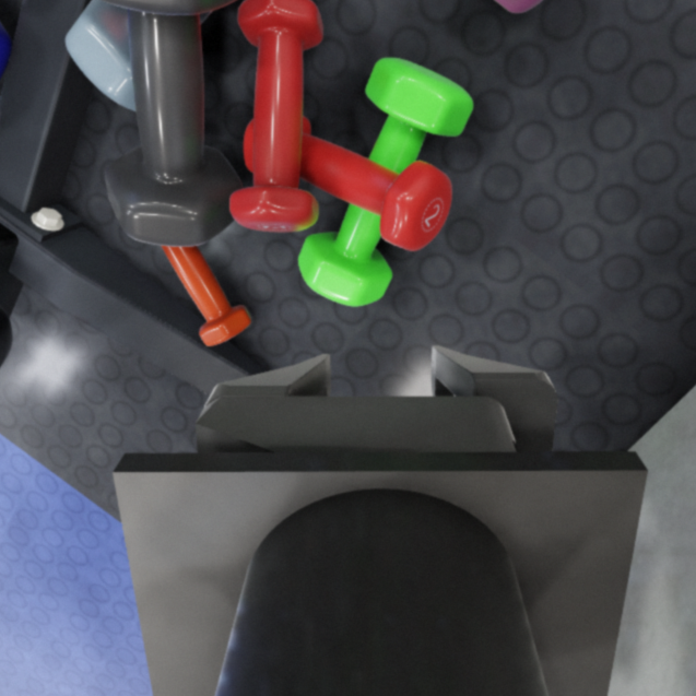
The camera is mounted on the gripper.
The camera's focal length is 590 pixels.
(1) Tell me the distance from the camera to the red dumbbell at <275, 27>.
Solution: 33.5cm
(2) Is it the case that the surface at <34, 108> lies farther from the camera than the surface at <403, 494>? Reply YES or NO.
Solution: YES
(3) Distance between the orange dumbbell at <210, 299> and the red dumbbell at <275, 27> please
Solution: 20.8cm
